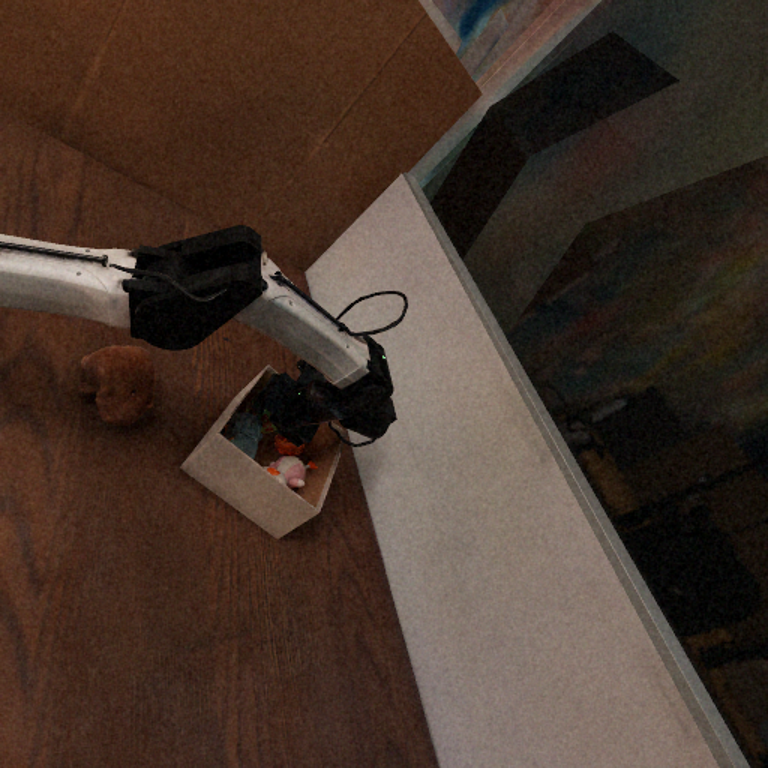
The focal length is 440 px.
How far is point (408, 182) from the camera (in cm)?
103.5
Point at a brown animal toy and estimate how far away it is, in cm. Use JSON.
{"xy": [132, 389], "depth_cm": 55.1}
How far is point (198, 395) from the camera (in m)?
0.718
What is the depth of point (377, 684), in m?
0.664
